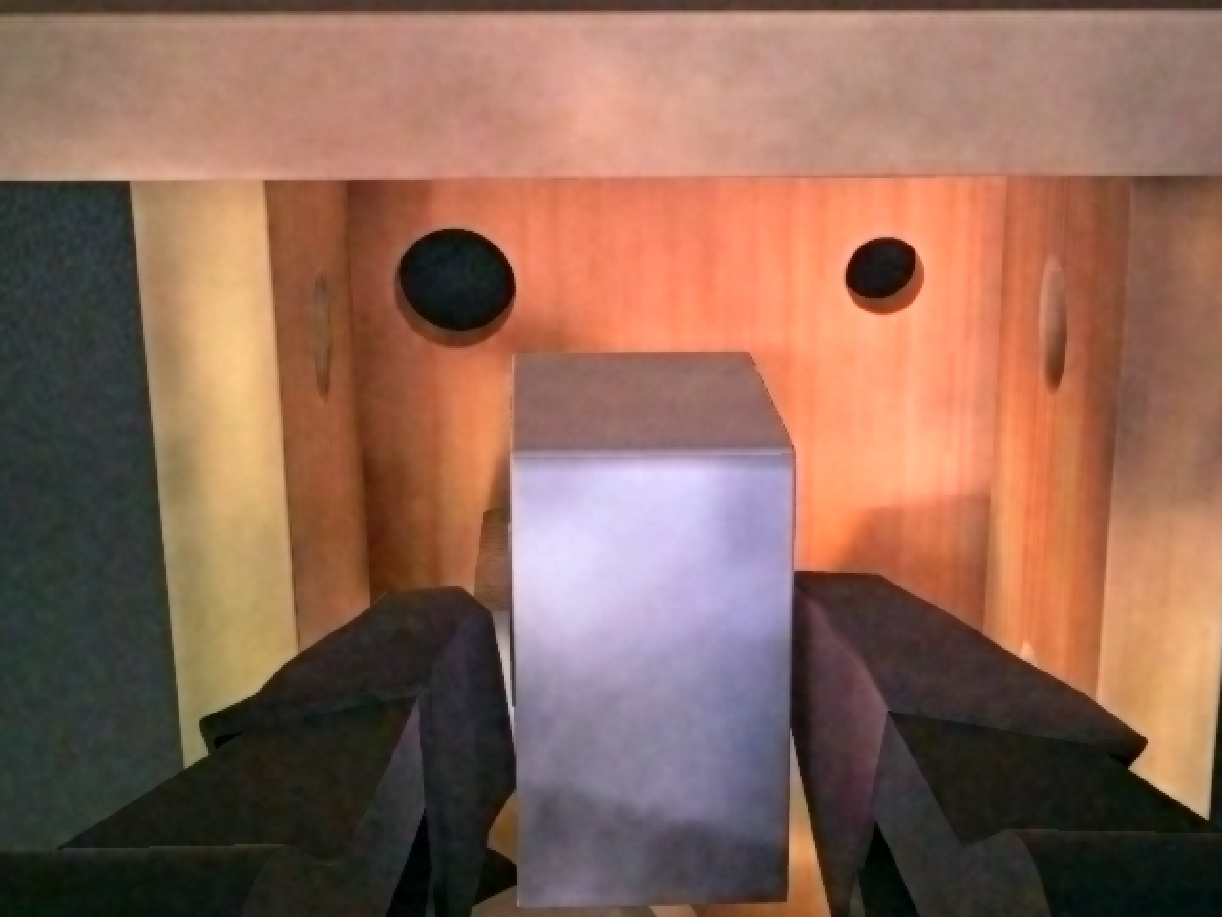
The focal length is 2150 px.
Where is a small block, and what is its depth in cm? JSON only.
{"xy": [673, 736], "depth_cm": 16.5}
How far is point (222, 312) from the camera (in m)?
0.23
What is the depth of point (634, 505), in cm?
16.0
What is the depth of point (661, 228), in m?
0.30
